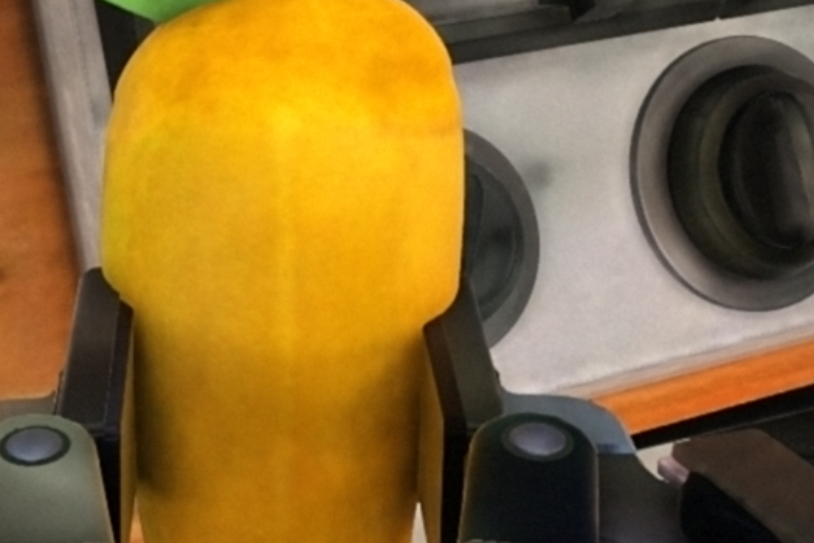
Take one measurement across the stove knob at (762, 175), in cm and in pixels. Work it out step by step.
Real size ≈ 4.6 cm
Edge pixels: (762, 65), (762, 280)
Size in the image = 280 - 65 = 215 px
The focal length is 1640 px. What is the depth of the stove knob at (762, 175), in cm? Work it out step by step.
Distance = focal length × real size / size in the image = 1640 × 4.6 / 215 = 35.1 cm
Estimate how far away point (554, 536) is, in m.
0.139
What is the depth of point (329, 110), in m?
0.175
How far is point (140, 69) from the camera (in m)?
0.186
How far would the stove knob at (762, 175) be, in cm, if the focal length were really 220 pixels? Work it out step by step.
Distance = focal length × real size / size in the image = 220 × 4.6 / 215 = 4.7 cm
